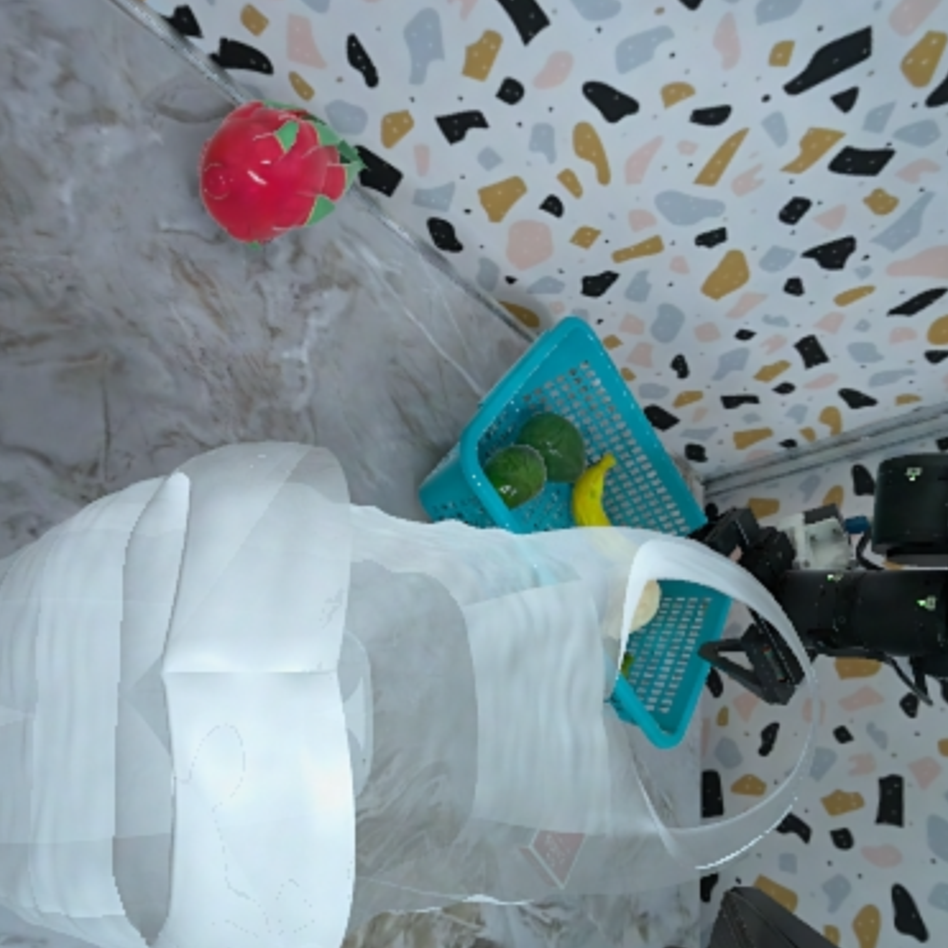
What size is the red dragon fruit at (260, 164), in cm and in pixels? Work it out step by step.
Physical size ~ 9.9 cm
Edge pixels: (217, 128), (324, 218)
Size in pixels = sqrt((324 - 217)**2 + (218 - 128)**2) = 140 px
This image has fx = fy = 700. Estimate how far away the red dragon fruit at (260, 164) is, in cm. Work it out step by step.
Depth = focal length * physical size / size in pixels = 700 * 9.9 / 140 = 49.5 cm
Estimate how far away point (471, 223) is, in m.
0.726
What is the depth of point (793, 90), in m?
0.559
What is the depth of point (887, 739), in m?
0.772
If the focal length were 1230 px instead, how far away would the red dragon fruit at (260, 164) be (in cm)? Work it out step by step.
Depth = focal length * physical size / size in pixels = 1230 * 9.9 / 140 = 87.0 cm
